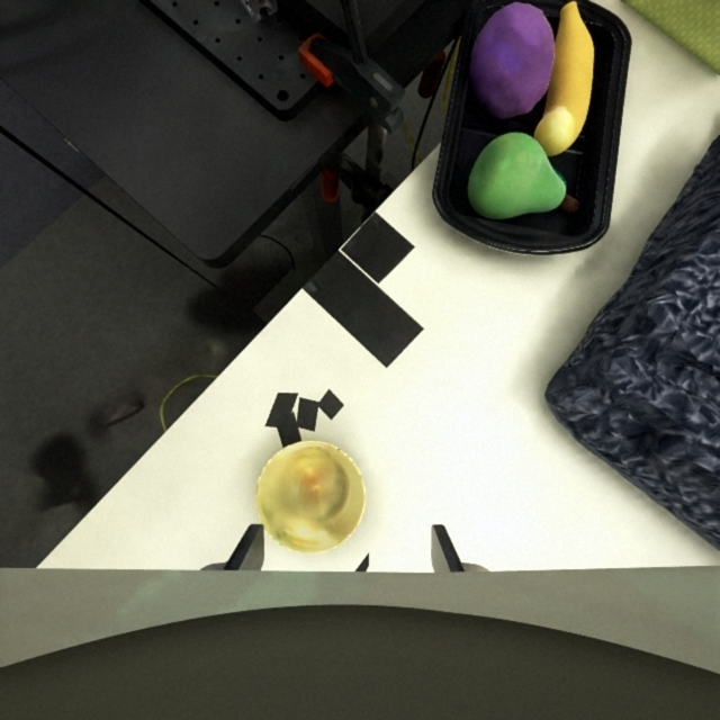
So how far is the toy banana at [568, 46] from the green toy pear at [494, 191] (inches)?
6.4 in
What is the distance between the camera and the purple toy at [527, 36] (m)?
0.257 m
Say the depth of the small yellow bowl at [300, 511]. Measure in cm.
26.9 cm
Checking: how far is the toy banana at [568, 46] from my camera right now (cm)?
28.4 cm
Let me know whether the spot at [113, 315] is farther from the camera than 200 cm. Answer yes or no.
no
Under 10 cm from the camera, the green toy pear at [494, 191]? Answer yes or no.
no
